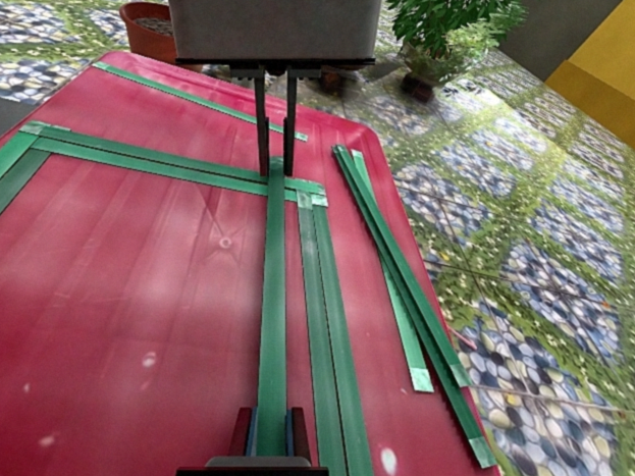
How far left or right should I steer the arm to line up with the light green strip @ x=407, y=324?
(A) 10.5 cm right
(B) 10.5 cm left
(A) 10.5 cm right
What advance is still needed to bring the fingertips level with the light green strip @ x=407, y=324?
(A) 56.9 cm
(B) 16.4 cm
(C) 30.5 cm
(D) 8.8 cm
(D) 8.8 cm
